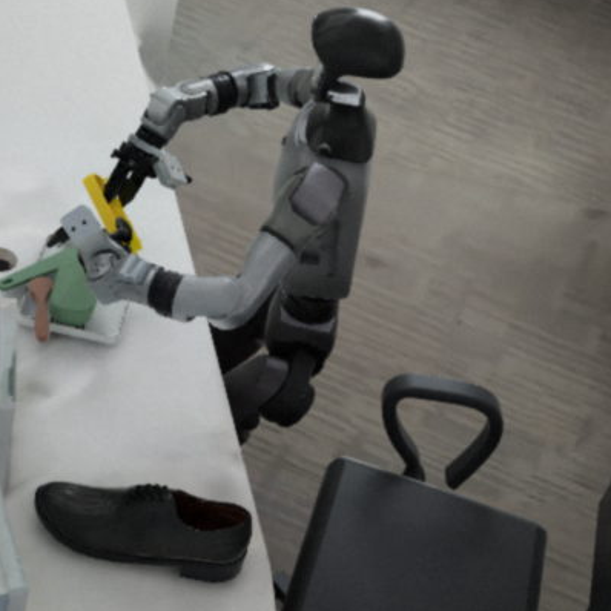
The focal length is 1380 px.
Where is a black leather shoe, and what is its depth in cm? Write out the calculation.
Position in the image: (95, 511)
Opposite edges: (34, 501), (246, 547)
Apparent size = √((246 − 34)² + (547 − 501)²) = 217 px
Real size ≈ 29.3 cm
Depth = focal length × real size / apparent size = 1380 × 29.3 / 217 = 186.3 cm
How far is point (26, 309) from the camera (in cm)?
216.0
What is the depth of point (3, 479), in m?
1.862
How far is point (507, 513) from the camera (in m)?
2.527
